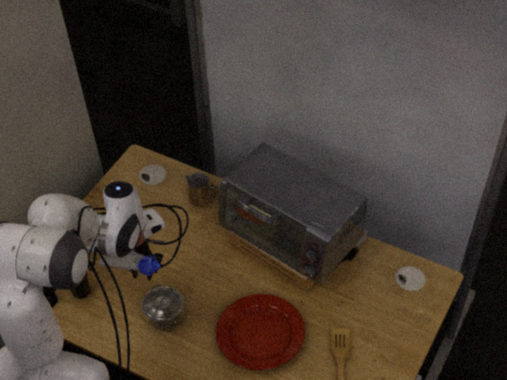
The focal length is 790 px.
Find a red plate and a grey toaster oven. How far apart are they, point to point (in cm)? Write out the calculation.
Red plate: at (244, 326), depth ≈ 229.8 cm
Grey toaster oven: at (268, 194), depth ≈ 226.7 cm
Difference across the image ≈ 38.7 cm
Depth difference = 229.8 - 226.7 = 3.1 cm
Straight-line distance = √(difference across the image² + depth difference²) = √(38.7² + 3.1²) = 38.8 cm
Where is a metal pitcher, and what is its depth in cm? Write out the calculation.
Position in the image: (197, 197)
Opposite edges: (200, 173), (204, 205)
Size in pixels = √((204 - 200)² + (205 - 173)²) = 32 px
Actual size ≈ 10.5 cm
Depth = focal length · actual size / size in pixels = 790 · 10.5 / 32 = 259.2 cm
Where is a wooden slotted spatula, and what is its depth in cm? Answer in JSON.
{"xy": [339, 358], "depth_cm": 223.9}
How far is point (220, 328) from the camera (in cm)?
227.3
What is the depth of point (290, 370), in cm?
222.6
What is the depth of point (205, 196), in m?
2.53
